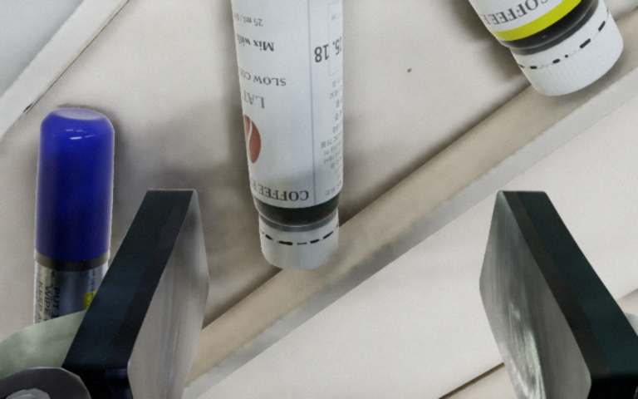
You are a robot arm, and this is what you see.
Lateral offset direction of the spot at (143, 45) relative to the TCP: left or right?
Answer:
left
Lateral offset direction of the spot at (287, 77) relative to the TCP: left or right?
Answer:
left
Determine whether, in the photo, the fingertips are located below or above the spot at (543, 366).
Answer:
Above.
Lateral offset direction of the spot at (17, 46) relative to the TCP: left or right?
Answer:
left
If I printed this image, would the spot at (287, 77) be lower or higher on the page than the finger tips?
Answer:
Higher.
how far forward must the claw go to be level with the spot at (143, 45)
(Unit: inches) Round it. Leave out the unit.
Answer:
2
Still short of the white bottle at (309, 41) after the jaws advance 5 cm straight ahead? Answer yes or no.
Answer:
No.
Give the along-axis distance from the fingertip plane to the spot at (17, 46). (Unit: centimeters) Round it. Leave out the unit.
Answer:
6
